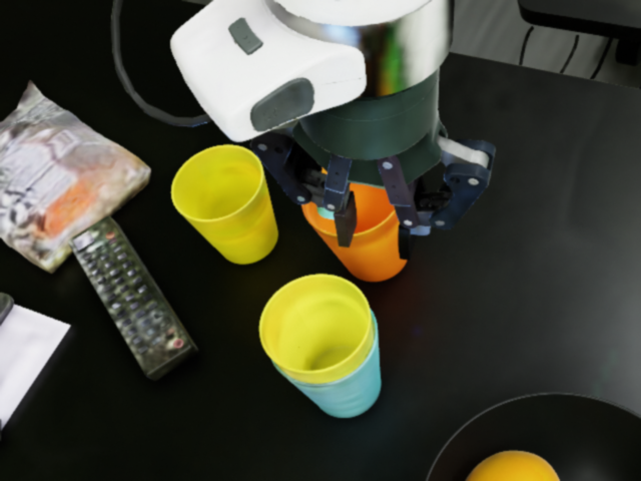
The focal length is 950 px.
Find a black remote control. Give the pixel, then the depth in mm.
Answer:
(97, 259), 831 mm

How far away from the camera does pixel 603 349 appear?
700 millimetres

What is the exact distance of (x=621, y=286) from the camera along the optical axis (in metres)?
0.726

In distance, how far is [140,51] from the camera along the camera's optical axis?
1.010 meters

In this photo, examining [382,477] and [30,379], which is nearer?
[382,477]

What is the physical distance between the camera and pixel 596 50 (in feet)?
6.034

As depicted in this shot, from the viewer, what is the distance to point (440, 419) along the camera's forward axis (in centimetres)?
69.8

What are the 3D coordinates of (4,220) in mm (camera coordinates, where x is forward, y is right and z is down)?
(877, -293, -18)

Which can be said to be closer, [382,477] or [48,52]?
[382,477]

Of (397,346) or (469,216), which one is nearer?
(397,346)

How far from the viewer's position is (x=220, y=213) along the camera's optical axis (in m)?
0.833

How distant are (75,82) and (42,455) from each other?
0.423 metres

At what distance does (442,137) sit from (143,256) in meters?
0.410

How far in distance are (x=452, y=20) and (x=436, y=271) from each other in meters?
0.360

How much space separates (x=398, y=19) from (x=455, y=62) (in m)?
0.515

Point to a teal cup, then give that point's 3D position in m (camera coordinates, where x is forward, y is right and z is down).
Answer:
(365, 393), at (0.684, 0.032, 0.110)

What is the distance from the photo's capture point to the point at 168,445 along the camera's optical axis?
737 millimetres

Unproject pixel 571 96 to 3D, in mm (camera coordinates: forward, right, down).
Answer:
(843, 224, -128)

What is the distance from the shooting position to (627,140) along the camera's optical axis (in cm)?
80.2

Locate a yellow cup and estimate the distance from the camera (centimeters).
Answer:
[296, 329], 69.8 centimeters
